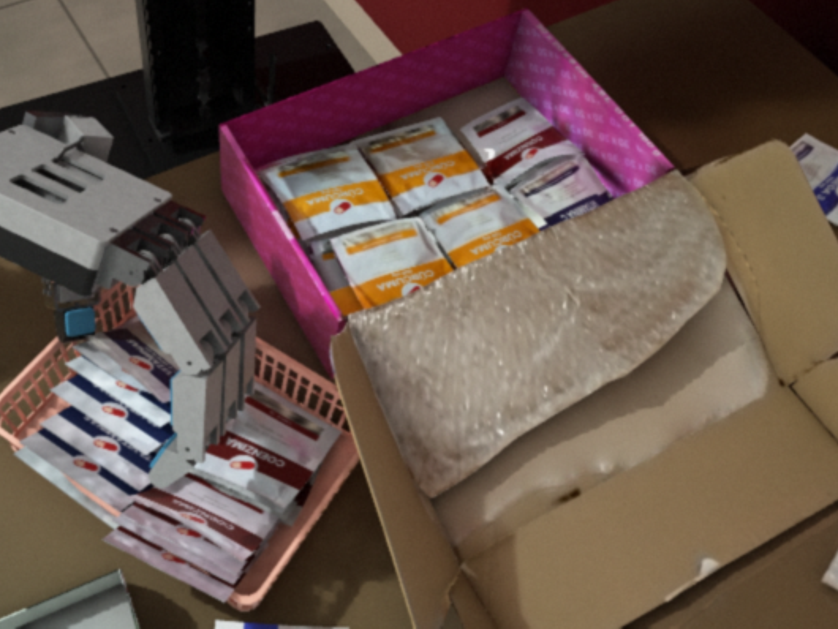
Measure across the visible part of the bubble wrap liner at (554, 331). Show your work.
Physical size ≈ 12.4 cm
Opposite edges: (516, 243), (584, 398)
Size in the image = √((584 − 516)² + (398 − 243)²) = 169 px
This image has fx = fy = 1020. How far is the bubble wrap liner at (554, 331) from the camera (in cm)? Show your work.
Distance from the camera = focal length × physical size ÷ size in the image = 1020 × 12.4 ÷ 169 = 74.8 cm
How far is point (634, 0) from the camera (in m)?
1.079
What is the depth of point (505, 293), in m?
0.748
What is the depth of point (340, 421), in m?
0.748
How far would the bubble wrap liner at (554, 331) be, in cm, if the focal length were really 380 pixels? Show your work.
Distance from the camera = focal length × physical size ÷ size in the image = 380 × 12.4 ÷ 169 = 27.9 cm
